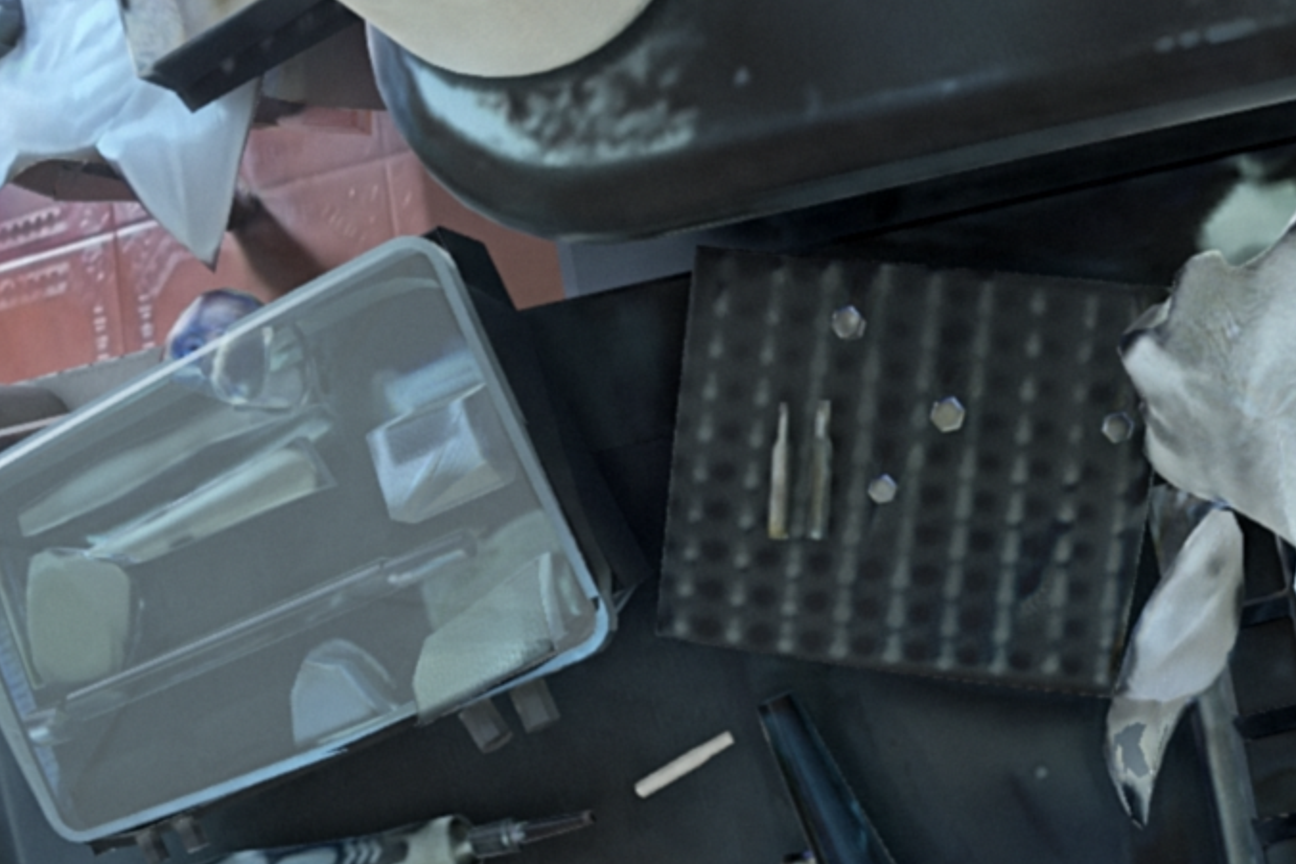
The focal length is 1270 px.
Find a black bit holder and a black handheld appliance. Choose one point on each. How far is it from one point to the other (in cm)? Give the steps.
Black bit holder: pixel (976, 522), depth ≈ 25.6 cm
Black handheld appliance: pixel (785, 723), depth ≈ 25.6 cm
Gap across the image ≈ 5.9 cm
Depth gap = 25.6 - 25.6 = 0.0 cm
Straight-line distance = √(gap across the image² + depth gap²) = √(5.9² + 0.0²) = 5.9 cm
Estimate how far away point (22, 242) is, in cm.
114.9
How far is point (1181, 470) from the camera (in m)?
0.233
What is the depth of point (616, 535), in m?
0.266
